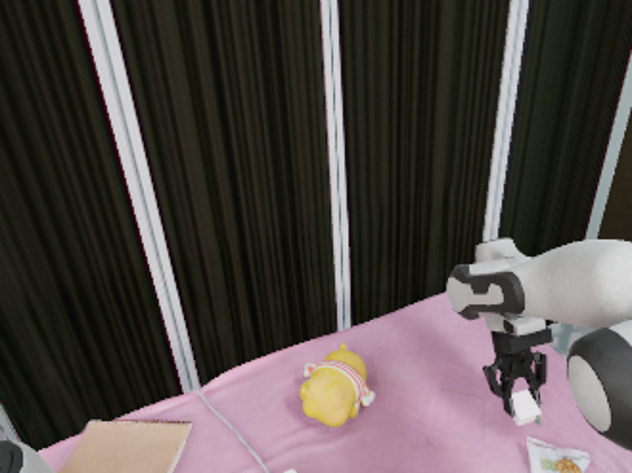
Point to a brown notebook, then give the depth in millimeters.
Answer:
(158, 452), 981 millimeters

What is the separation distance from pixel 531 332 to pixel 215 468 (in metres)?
0.664

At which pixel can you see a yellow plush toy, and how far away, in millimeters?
[343,387], 954 millimeters

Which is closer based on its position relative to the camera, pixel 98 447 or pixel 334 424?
pixel 334 424

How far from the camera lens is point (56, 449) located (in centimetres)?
103.1

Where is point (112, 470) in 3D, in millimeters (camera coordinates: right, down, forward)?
(-376, 442, 963)

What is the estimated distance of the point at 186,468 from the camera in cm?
95.8

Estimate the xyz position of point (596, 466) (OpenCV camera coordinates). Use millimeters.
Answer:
(553, 452, 840)

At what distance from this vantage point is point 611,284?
0.431 metres

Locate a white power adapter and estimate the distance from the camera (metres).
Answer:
(527, 410), 0.857 metres

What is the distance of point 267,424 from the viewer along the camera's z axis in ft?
3.324

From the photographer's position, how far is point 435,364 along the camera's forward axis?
1.085m

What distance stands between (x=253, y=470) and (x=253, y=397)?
0.544ft

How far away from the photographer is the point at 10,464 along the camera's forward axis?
0.280 m

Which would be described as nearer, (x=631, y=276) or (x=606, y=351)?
(x=606, y=351)

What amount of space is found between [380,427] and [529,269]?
55.1 centimetres

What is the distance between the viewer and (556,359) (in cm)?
105.4

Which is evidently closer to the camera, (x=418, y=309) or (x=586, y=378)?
(x=586, y=378)

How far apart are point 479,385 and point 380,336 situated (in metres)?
0.278

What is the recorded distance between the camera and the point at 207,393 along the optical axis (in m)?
1.098
